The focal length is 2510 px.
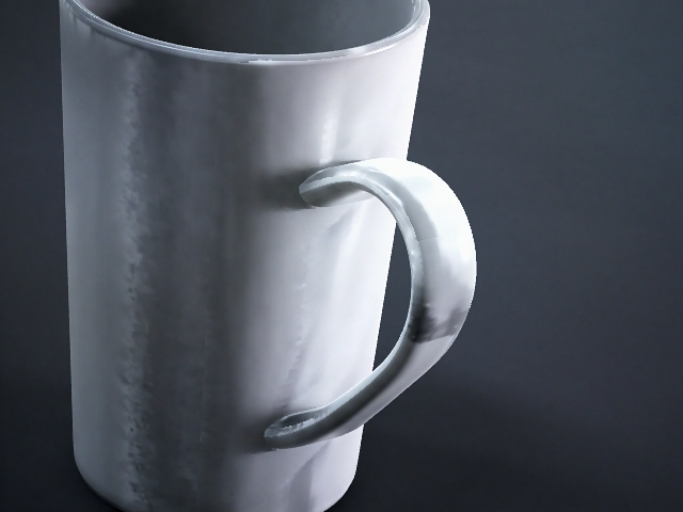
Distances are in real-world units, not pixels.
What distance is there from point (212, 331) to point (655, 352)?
0.178m

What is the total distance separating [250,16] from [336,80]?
0.078 m

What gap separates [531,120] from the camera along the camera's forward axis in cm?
85.0

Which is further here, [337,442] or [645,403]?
[645,403]

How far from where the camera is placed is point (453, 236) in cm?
53.4

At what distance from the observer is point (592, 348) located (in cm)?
70.0

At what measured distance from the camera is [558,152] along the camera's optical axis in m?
0.827

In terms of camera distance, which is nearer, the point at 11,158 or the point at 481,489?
the point at 481,489

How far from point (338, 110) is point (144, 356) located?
76mm

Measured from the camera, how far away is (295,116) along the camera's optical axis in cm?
54.4

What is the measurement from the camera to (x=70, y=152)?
1.883ft

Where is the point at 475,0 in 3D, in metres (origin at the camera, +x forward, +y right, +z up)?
(0.955, 0.051, 0.097)

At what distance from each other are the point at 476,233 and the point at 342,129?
218mm

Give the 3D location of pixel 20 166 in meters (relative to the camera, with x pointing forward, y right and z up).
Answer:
(0.782, -0.100, 0.028)

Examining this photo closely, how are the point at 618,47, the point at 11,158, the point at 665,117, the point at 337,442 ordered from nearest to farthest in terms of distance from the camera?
the point at 337,442 < the point at 11,158 < the point at 665,117 < the point at 618,47

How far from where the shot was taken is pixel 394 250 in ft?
2.455

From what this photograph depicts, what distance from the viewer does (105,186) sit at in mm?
563

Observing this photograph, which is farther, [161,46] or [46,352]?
[46,352]

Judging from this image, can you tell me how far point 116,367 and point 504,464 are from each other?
11.2 cm

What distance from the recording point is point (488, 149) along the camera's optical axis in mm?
824

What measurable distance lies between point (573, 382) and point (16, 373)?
150mm

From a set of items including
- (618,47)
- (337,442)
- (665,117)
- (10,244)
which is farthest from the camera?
(618,47)

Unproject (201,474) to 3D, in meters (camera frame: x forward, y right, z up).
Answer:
(0.586, -0.033, -0.051)
